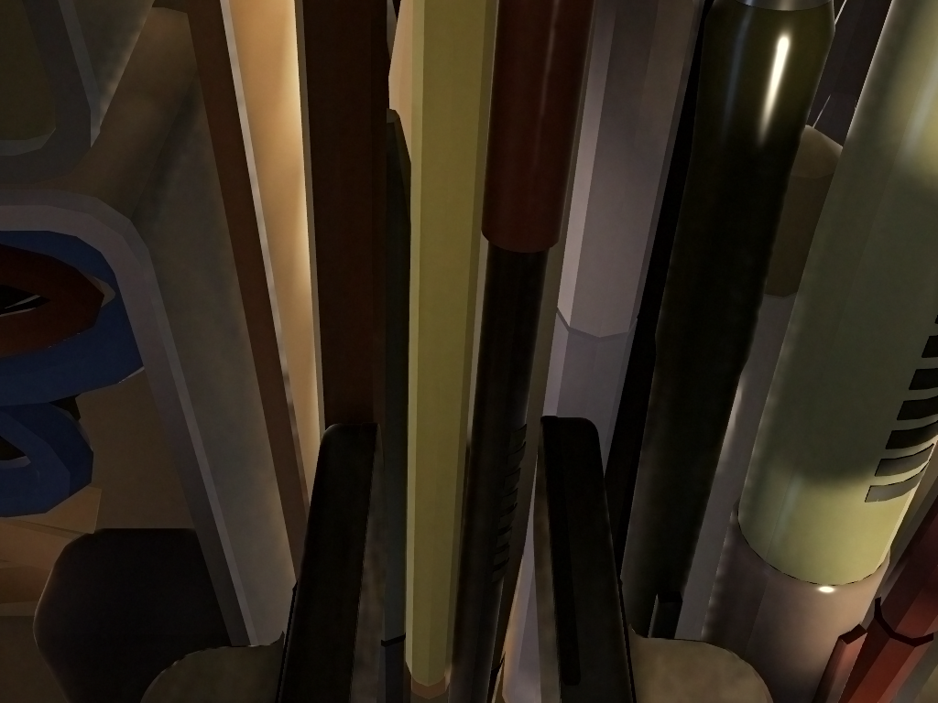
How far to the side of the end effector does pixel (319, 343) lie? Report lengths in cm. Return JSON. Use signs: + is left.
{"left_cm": 1.6}
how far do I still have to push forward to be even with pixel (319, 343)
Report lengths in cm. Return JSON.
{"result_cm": 0.6}
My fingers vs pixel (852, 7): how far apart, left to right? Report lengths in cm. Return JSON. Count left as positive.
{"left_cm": -4.3}
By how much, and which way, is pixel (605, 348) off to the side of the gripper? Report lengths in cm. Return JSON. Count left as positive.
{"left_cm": -1.7}
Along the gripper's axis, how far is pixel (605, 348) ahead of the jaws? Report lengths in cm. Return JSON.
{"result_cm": 0.6}
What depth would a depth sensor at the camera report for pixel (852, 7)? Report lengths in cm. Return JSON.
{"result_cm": 10.1}
